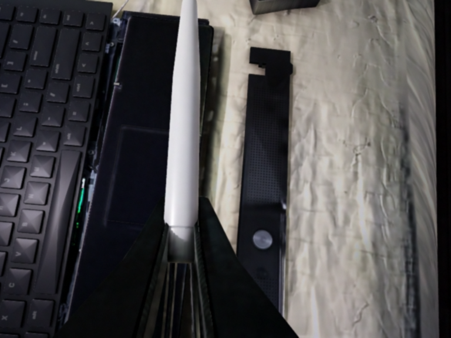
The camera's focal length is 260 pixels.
1. How far away is the black speaker cover strip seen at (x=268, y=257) from the hand's fingertips? Answer in cm.
Close to 13.4 cm.
